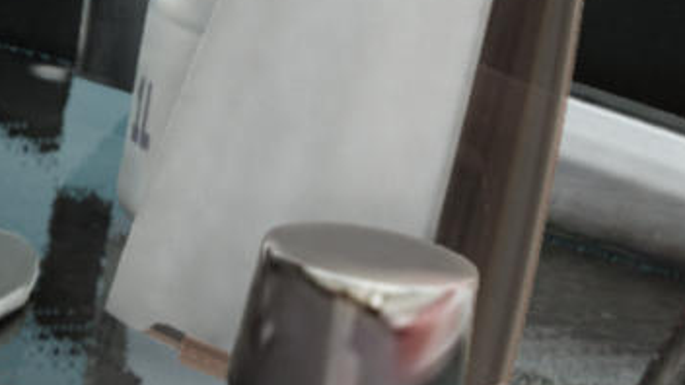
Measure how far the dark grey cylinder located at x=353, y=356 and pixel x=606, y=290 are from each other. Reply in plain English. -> roughly 28.0 centimetres
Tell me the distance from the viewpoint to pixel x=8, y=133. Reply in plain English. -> It's roughly 110.6 centimetres from the lens.
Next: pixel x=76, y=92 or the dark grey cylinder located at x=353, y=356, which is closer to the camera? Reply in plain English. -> Going with the dark grey cylinder located at x=353, y=356.
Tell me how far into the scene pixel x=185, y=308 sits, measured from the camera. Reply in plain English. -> 89.8 centimetres.
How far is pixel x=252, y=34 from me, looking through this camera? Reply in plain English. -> Close to 89.2 centimetres.
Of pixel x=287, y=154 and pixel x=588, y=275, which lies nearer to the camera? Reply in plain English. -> Pixel x=287, y=154 is nearer.
